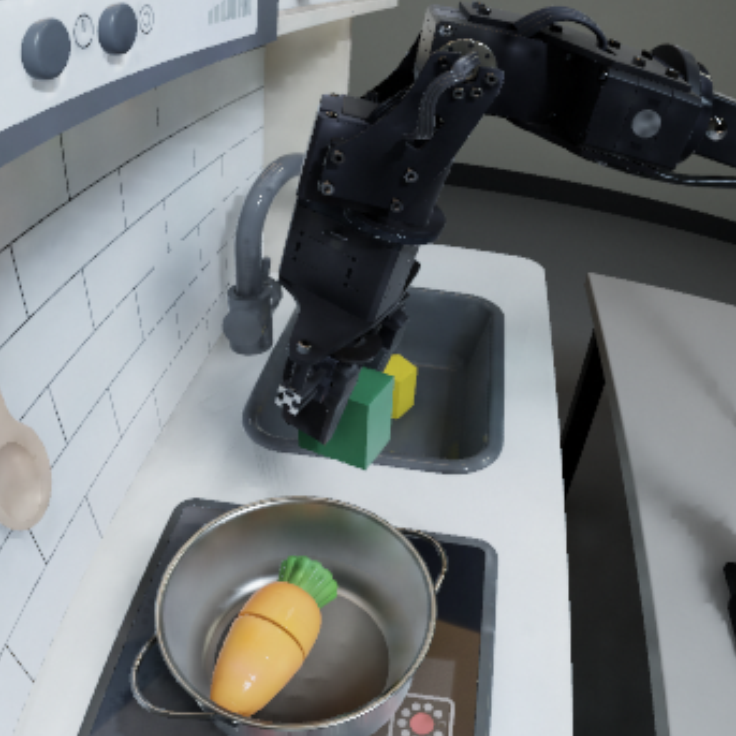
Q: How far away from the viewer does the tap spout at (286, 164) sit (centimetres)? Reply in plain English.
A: I'd estimate 47.5 centimetres.
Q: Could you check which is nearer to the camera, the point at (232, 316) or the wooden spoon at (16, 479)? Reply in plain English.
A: I'd say the wooden spoon at (16, 479).
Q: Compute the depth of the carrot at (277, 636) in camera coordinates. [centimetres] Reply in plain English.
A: Around 25.9 centimetres.
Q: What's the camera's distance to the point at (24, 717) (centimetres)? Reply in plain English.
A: Roughly 25.6 centimetres from the viewpoint.
